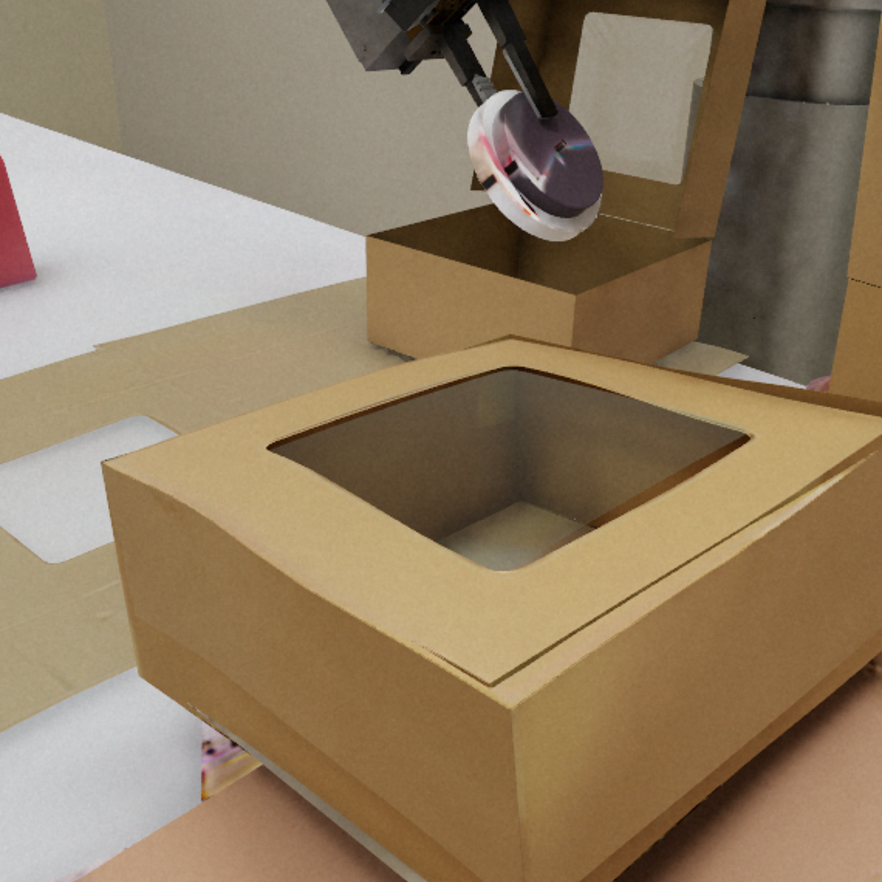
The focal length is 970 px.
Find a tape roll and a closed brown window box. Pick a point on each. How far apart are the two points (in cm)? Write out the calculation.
Tape roll: at (550, 201), depth ≈ 53.5 cm
Closed brown window box: at (403, 635), depth ≈ 18.5 cm
Offset across the image ≈ 17.0 cm
Depth offset = 53.5 - 18.5 = 35.0 cm
Straight-line distance = √(offset across the image² + depth offset²) = √(17.0² + 35.0²) = 38.9 cm
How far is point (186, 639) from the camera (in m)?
0.260
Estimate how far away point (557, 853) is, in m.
0.185
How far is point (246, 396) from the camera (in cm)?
54.3
